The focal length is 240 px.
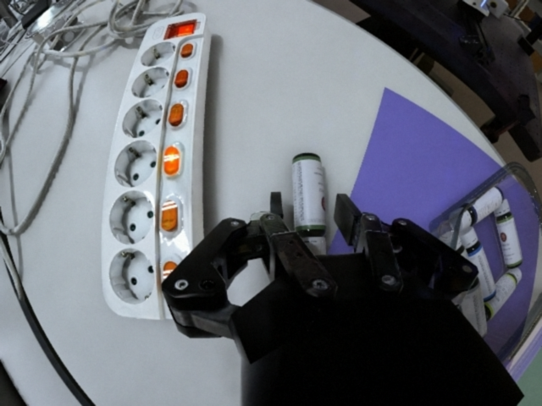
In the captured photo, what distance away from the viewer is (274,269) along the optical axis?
10.3cm

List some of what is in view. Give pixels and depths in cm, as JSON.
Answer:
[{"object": "yellow-green banded bottle", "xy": [508, 284], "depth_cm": 14.9}, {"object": "white power strip", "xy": [158, 111], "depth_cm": 19.0}, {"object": "power cord", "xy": [136, 31], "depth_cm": 21.6}, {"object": "green banded bottle", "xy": [314, 210], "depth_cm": 16.7}]

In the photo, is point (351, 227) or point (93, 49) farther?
point (93, 49)

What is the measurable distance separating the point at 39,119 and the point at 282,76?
14.13 inches

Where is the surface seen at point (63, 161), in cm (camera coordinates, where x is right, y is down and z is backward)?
(-24.4, -4.8, -20.0)

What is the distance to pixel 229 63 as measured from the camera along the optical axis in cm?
23.1

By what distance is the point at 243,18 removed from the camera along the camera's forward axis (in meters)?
0.256

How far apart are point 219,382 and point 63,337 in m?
0.176

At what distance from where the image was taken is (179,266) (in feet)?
0.282

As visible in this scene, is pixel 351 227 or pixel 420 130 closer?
pixel 351 227

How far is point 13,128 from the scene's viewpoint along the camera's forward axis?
0.681 feet

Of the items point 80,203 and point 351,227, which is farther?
point 80,203

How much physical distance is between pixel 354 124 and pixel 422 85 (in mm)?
136

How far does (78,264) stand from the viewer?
174 millimetres

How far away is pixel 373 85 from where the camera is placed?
0.229 m

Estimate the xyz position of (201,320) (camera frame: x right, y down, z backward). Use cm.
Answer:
(-2.5, 4.2, -7.6)

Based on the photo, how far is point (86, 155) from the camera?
202mm

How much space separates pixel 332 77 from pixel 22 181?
0.420 m
